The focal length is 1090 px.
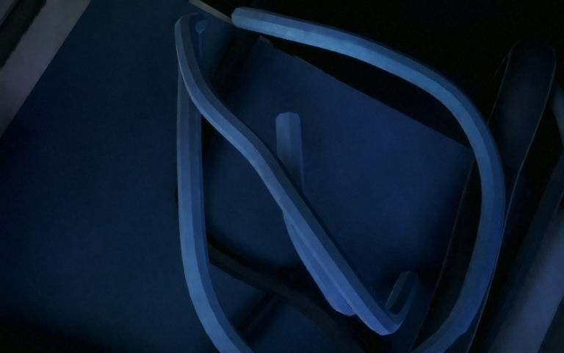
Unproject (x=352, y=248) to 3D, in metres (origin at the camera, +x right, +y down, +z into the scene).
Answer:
(0.022, 0.022, 0.338)

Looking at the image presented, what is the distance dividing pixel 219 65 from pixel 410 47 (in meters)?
0.104

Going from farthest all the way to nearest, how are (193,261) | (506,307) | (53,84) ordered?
(53,84) → (506,307) → (193,261)

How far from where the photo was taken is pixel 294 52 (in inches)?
14.08

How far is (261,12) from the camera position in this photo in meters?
0.326

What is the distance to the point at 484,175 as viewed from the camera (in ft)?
1.041

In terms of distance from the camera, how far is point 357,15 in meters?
0.416

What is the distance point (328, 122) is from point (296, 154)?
61mm

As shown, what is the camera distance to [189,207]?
0.284m

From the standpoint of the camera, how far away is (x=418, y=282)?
0.321m

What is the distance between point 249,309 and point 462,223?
0.227ft

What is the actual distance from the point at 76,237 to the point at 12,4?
8.2 cm

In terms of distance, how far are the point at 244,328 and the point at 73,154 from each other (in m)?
0.077

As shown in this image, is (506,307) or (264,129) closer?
(506,307)

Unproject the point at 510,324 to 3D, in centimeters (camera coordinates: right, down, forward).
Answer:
(7.1, 4.6, 33.7)

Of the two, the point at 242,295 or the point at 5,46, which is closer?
the point at 242,295

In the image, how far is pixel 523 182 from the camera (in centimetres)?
34.9

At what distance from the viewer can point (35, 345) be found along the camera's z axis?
0.322 metres

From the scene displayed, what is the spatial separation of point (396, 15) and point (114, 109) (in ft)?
0.381

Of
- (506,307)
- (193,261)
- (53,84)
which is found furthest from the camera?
(53,84)

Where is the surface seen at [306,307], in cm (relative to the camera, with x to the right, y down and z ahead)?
(0.7, 3.9, 32.4)

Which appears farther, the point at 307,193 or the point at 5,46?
the point at 5,46

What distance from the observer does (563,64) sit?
0.373 metres
